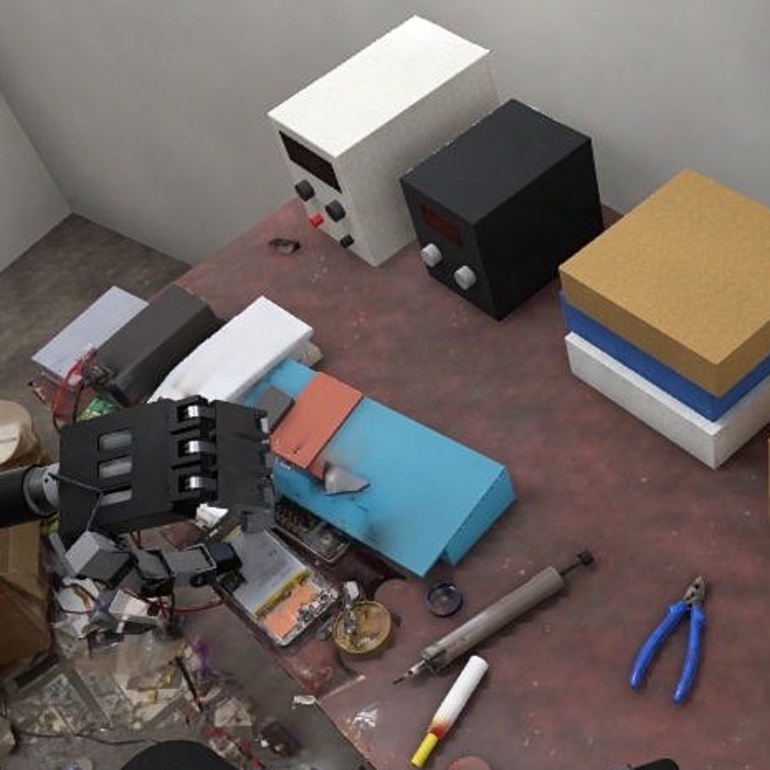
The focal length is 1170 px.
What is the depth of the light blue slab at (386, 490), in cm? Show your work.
Actual size ~ 12.6 cm
Endpoints: (357, 540), (425, 426)
Size in pixels = sqrt((425 - 357)**2 + (540 - 426)**2) = 133 px
Distance = focal length * actual size / size in pixels = 1170 * 12.6 / 133 = 110.8 cm
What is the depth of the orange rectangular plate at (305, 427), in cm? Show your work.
Actual size ~ 9.6 cm
Endpoints: (282, 458), (341, 382)
Size in pixels = sqrt((341 - 282)**2 + (458 - 382)**2) = 96 px
Distance = focal length * actual size / size in pixels = 1170 * 9.6 / 96 = 117.0 cm
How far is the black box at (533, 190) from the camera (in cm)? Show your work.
Actual size ~ 20.9 cm
Endpoints: (426, 266), (593, 148)
Size in pixels = sqrt((593 - 426)**2 + (266 - 148)**2) = 204 px
Distance = focal length * actual size / size in pixels = 1170 * 20.9 / 204 = 119.9 cm
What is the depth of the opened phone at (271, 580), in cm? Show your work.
Actual size ~ 7.3 cm
Endpoints: (242, 611), (297, 553)
Size in pixels = sqrt((297 - 242)**2 + (611 - 553)**2) = 80 px
Distance = focal length * actual size / size in pixels = 1170 * 7.3 / 80 = 106.8 cm
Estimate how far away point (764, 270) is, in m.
1.004
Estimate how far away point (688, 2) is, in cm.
123.8
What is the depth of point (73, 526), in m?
1.006
